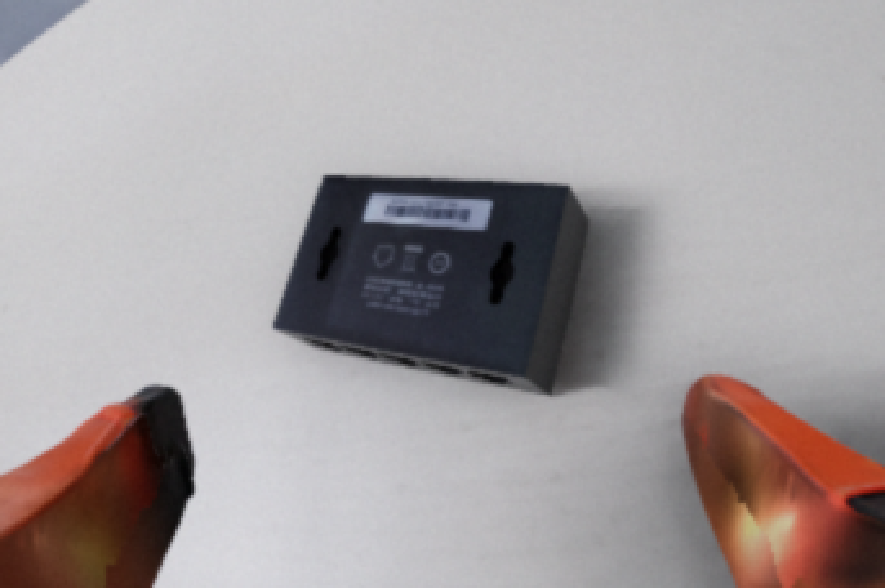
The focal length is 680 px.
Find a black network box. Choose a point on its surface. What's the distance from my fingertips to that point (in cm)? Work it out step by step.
Where the fingertips would meet: pixel (443, 424), depth ≈ 12.4 cm
Black network box: pixel (452, 241), depth ≈ 18.4 cm
Forward = object depth − fingertip depth = 18.4 − 12.4 = 6.0 cm
Right of the fingertips ≈ 0.5 cm
Down from the fingertips ≈ -3.7 cm
Total distance = √(forward² + right² + down²) = √(6.0² + 0.5² + (-3.7)²) = 7.1 cm
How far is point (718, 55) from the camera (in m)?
0.19
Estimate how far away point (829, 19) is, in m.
0.17
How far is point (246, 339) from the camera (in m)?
0.24
